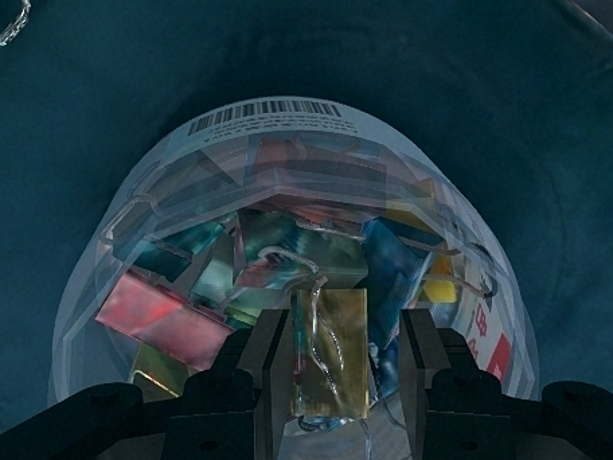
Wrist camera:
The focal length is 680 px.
<question>Let me know the depth of the spot at <215, 386>. Tell me briefly.</question>
<answer>Looks like 119 millimeters.</answer>
<question>Report the point-to-point distance between the yellow binder clip at <325, 320> and the spot at <533, 432>. Tell me briefly.</question>
<answer>I get 70 millimeters.</answer>
<question>What depth does the camera see the yellow binder clip at <325, 320> at? Tell me briefly.</question>
<answer>Approximately 171 millimeters.</answer>
